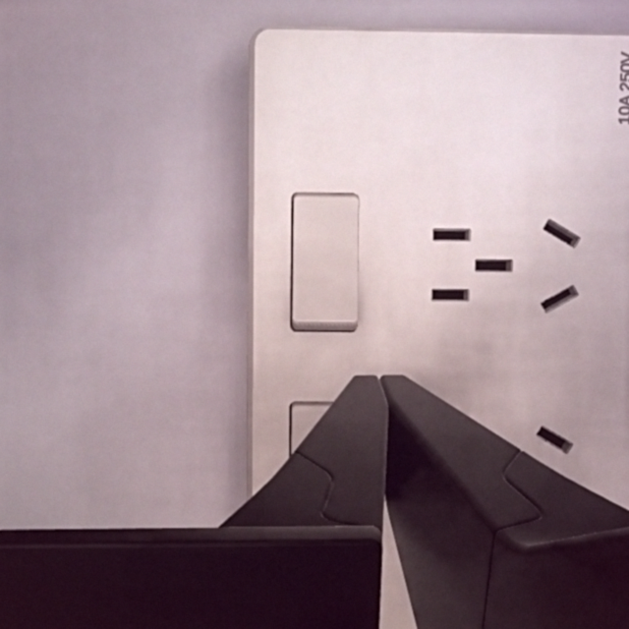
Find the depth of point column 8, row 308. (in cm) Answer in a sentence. Looking through the camera, point column 8, row 308 is about 16.1 centimeters away.
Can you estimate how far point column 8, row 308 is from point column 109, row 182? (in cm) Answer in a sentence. Measured in 3D, the distance from point column 109, row 182 to point column 8, row 308 is 4.1 centimeters.
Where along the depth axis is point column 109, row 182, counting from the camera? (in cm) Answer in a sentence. The z-distance from the camera to point column 109, row 182 is 16.0 centimeters.
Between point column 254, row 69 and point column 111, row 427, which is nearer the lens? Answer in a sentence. From the camera's viewpoint, the closer of point column 111, row 427 and point column 254, row 69 is point column 254, row 69.
